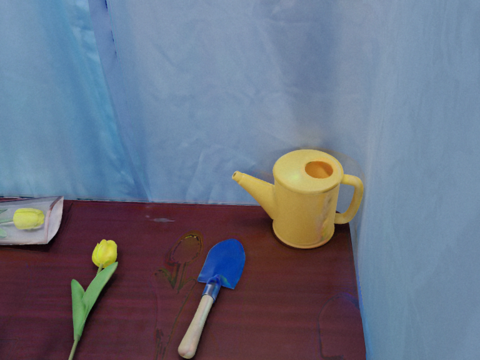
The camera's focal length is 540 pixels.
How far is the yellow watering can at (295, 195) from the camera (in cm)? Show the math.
True size ≈ 13.3 cm
Opposite edges: (269, 216), (339, 161)
Size in the image = √((339 - 269)² + (216 - 161)²) = 89 px
Distance = focal length · true size / size in the image = 540 · 13.3 / 89 = 80.7 cm
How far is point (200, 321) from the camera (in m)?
0.700
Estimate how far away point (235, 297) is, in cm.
75.1
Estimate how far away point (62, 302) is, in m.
0.749
